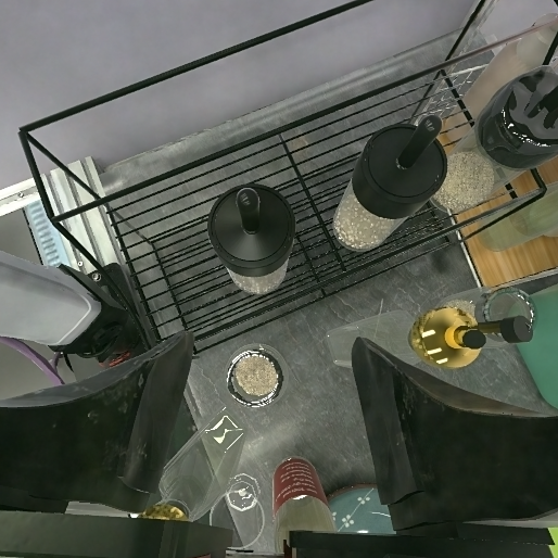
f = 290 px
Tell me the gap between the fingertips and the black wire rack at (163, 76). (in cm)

21.6 centimeters

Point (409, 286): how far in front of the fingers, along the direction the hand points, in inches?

9.0 inches

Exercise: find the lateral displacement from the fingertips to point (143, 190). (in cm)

21.4 centimeters left

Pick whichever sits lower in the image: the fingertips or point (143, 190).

the fingertips

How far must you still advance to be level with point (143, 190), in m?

0.354 meters

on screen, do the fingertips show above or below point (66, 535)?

above

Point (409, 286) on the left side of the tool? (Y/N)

N

